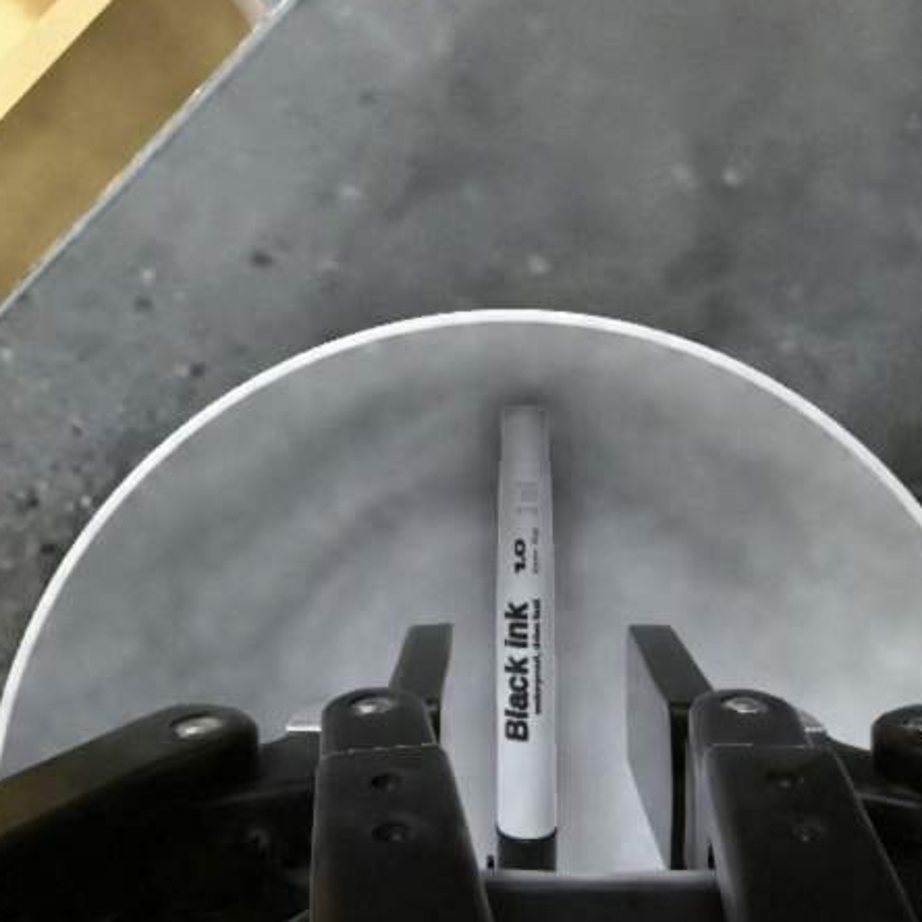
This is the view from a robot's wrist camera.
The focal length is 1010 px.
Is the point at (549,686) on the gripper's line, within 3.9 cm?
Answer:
yes
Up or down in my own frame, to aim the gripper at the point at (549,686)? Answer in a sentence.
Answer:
Move the gripper down.
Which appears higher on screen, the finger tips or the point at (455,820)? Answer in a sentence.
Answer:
In the photo, the finger tips appear higher than the point at (455,820).
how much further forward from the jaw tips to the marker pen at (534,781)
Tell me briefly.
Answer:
Roughly 4.1 cm ahead of the tips.
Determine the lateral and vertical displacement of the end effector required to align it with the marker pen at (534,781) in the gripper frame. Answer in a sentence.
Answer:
You'd move 0.1 cm right and 3.3 cm down.
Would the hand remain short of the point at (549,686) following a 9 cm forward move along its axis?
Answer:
no
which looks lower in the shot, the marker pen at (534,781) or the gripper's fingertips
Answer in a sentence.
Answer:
In the shot, the marker pen at (534,781) appears lower than the gripper's fingertips.
